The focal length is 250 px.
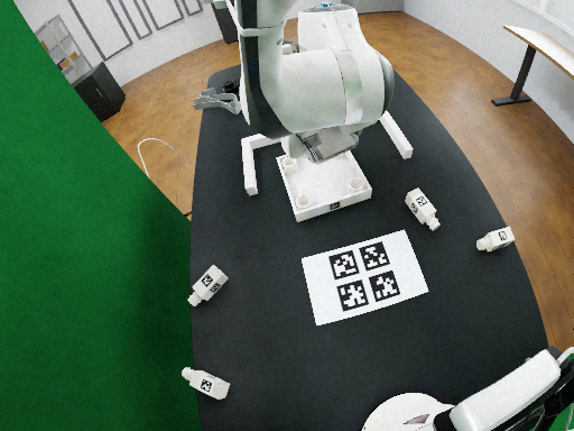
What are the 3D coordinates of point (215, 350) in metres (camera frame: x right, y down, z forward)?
(-0.132, 0.251, 0.415)

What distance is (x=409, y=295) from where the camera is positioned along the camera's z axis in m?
0.400

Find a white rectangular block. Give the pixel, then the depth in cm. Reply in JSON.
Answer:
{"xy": [210, 286], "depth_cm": 45.0}

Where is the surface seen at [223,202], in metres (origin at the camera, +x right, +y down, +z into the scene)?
(-0.148, -0.030, 0.582)

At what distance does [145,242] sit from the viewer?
2.483 feet

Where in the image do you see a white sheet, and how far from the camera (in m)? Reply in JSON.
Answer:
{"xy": [350, 291], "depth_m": 0.428}

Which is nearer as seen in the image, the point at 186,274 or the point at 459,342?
the point at 459,342

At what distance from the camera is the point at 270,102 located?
0.236 m

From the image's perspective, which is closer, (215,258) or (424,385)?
(424,385)

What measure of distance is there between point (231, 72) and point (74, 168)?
2.373ft

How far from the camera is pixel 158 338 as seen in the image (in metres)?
0.679

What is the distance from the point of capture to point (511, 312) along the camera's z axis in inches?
12.87

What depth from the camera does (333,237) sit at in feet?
1.596

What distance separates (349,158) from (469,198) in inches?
11.50

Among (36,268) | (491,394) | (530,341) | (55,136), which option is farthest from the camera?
(55,136)

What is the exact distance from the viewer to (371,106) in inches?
9.74

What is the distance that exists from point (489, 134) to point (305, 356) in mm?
1988

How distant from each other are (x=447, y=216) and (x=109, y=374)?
2.805 ft

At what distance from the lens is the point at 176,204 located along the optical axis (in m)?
1.608
